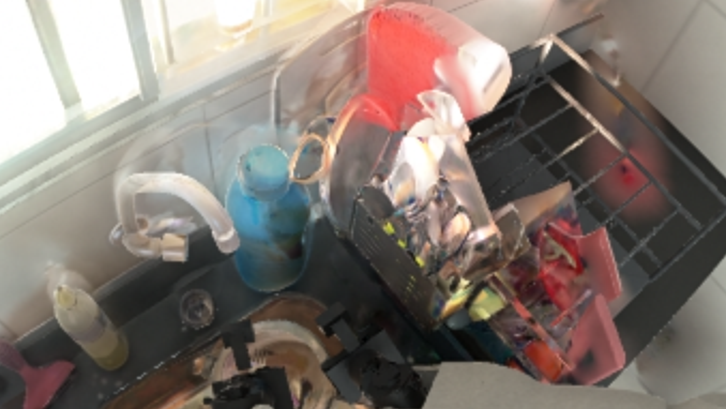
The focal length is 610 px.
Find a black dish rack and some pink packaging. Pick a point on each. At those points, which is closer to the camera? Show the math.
Black dish rack: pixel (500, 185), depth ≈ 118.2 cm
Pink packaging: pixel (594, 268), depth ≈ 86.5 cm
Depths: 86.5 < 118.2
Answer: pink packaging
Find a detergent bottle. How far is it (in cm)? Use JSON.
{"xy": [108, 354], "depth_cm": 86.1}
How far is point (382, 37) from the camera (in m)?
0.77
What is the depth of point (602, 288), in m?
0.87
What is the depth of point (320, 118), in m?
0.89
